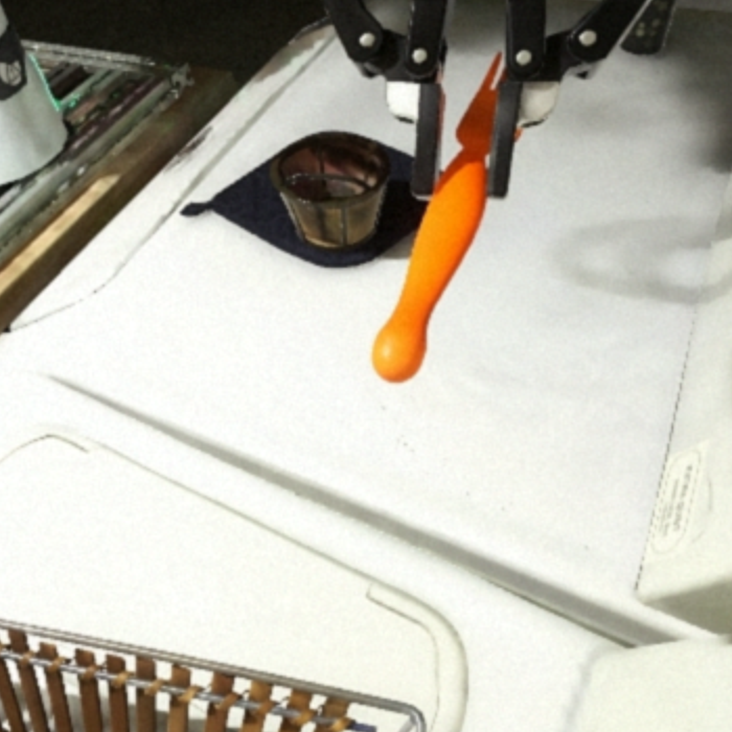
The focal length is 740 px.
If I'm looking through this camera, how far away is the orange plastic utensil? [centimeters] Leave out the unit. 23.7
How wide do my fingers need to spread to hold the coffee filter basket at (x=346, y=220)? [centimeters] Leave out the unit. 7.8
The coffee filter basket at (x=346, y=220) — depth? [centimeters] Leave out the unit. 55.8
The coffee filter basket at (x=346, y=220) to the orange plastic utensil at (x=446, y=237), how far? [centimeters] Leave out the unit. 32.3
